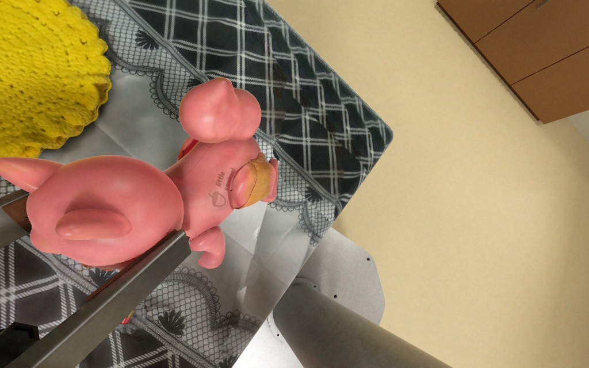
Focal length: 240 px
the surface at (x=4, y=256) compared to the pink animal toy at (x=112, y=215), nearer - The pink animal toy at (x=112, y=215).
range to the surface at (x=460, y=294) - 143.6 centimeters.
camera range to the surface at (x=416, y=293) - 133.6 centimeters.
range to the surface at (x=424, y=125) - 161.2 centimeters.
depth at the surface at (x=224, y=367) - 32.1 centimeters.
